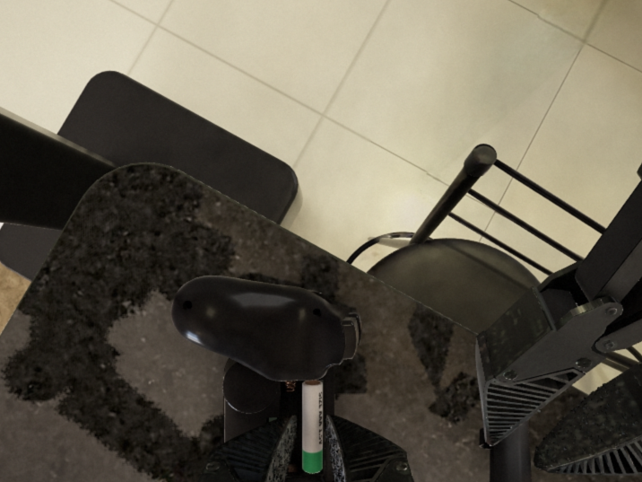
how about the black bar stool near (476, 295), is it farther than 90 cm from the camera no
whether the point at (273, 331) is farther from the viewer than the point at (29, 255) no
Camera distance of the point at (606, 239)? 13.8 cm
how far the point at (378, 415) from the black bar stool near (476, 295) 36.5 cm
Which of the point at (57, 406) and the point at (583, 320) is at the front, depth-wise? the point at (583, 320)
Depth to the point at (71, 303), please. 23.8 cm
